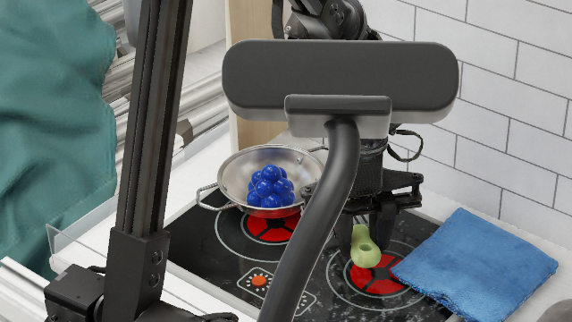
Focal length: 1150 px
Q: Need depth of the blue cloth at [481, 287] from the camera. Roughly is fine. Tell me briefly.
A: Around 94 centimetres.
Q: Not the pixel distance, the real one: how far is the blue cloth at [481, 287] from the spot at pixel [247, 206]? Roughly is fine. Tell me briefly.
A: It's about 21 centimetres.
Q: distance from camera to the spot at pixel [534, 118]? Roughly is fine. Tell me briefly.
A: About 94 centimetres from the camera.
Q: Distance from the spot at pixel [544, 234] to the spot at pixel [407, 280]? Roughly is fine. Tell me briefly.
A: 14 centimetres
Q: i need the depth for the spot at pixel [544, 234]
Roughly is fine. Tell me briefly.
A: The camera is 100 centimetres from the spot at pixel [544, 234].
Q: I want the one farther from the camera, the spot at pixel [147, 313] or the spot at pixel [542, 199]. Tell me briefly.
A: The spot at pixel [542, 199], it's more distant.
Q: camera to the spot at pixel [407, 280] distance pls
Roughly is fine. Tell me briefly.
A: Its depth is about 95 centimetres.
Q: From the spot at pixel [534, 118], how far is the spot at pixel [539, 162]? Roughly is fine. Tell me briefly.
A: Somewhere around 4 centimetres.
